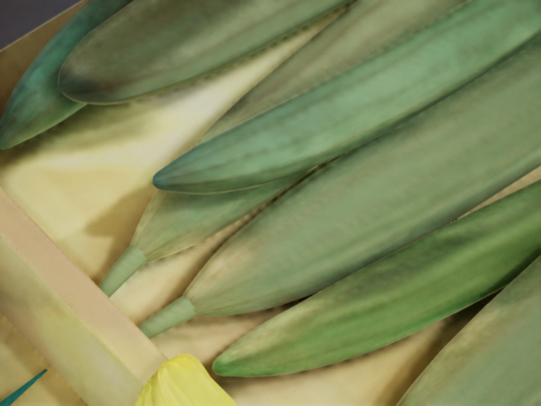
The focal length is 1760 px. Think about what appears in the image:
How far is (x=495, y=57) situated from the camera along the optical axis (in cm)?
74.2

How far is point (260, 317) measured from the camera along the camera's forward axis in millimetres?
721

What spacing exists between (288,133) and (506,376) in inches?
5.00

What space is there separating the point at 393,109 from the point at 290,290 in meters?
0.085

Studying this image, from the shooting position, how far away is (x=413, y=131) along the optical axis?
72.4cm

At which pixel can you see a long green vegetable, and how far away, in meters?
[482, 36], 0.738 meters

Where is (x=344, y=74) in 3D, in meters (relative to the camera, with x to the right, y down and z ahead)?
(0.030, -0.052, 0.717)

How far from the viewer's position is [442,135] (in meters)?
0.722

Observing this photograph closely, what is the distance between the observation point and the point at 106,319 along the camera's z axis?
0.645 metres

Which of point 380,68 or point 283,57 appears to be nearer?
point 380,68

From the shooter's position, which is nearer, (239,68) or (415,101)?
(415,101)

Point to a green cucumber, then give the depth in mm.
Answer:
[486, 241], 717 mm

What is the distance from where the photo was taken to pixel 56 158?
2.461 ft

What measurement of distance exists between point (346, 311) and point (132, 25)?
14.5cm

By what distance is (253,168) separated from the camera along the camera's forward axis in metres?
0.685

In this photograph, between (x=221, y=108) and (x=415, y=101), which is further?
(x=221, y=108)

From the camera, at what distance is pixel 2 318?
705 mm

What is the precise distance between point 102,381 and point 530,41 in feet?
0.793

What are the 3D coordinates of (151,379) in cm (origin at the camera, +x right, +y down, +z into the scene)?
(-3.9, 5.8, 57.3)
